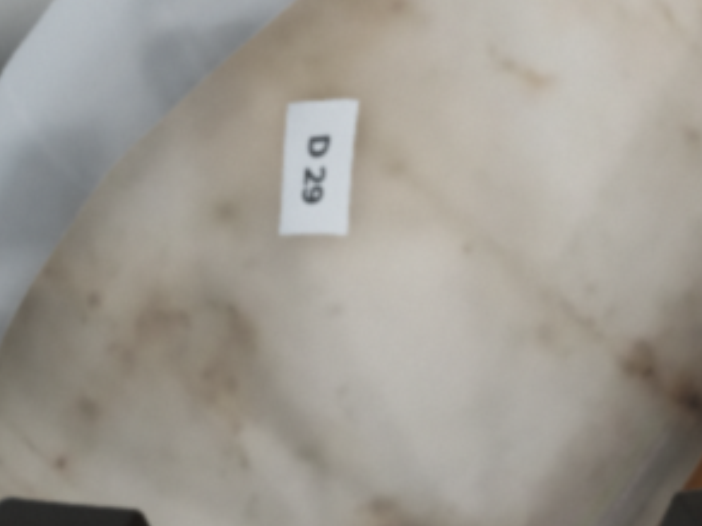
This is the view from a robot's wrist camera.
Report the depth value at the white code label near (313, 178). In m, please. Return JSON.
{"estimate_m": 0.154}
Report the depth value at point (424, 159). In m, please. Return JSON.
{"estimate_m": 0.155}
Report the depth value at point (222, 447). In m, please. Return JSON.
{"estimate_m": 0.159}
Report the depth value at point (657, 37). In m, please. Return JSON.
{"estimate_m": 0.150}
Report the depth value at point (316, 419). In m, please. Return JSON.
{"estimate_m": 0.156}
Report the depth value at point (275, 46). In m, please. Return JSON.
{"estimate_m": 0.160}
